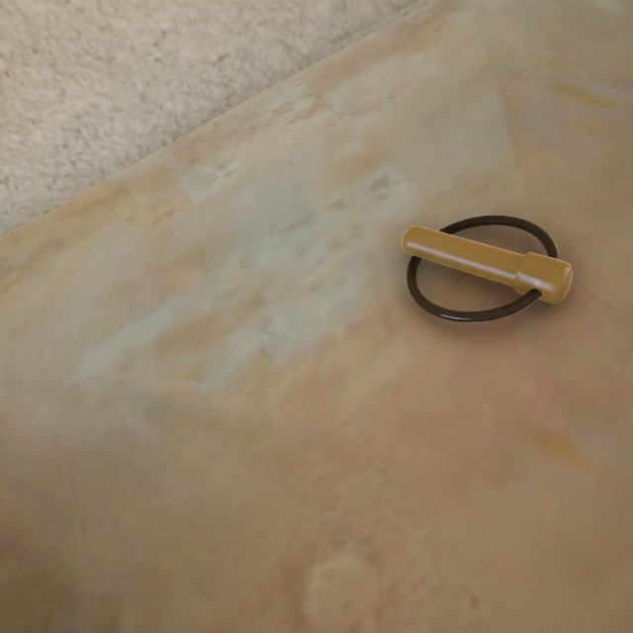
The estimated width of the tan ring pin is 4.8cm.
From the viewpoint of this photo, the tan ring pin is 17.0cm away.
